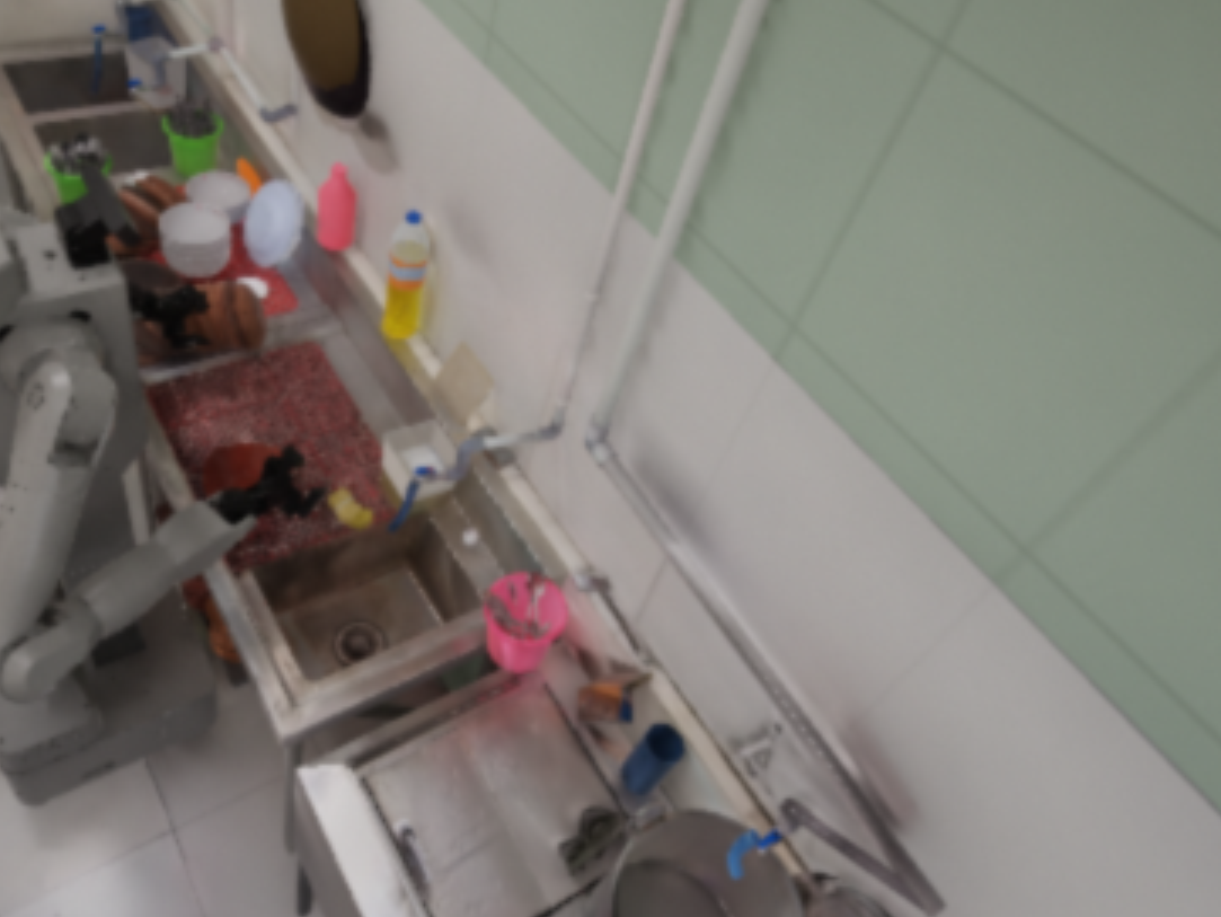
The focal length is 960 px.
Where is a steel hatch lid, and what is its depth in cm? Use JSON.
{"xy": [451, 840], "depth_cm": 168.6}
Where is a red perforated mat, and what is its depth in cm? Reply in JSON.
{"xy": [184, 434], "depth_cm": 218.8}
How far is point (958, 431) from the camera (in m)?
1.128
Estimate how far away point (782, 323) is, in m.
1.314
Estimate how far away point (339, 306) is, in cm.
247.5
